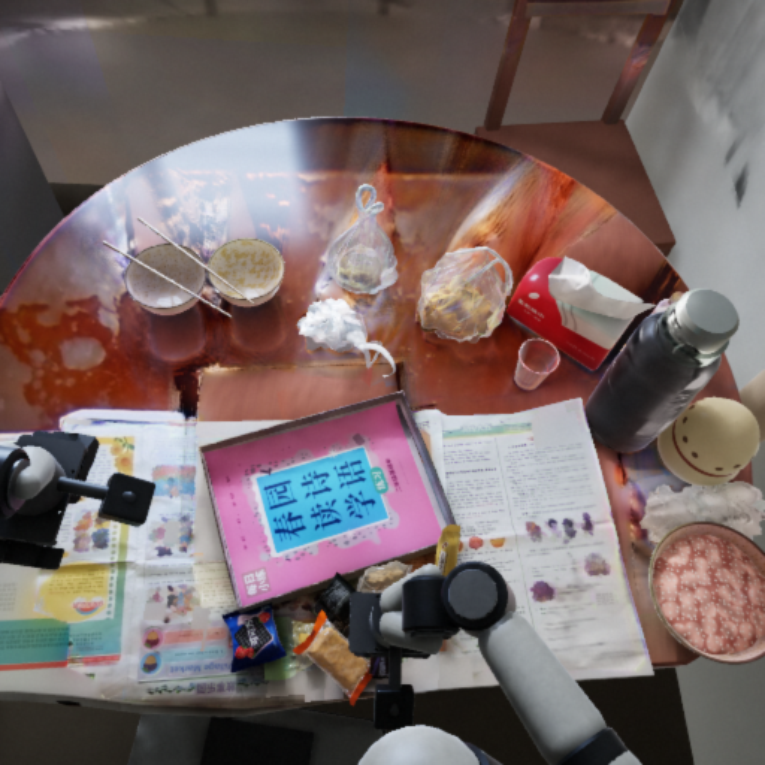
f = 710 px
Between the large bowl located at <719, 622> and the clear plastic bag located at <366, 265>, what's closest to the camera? The large bowl is nearer the lens.
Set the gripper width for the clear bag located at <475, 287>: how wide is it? It measures about 5.2 in.
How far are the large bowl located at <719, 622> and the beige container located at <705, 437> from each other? Looks like 9.5 in.
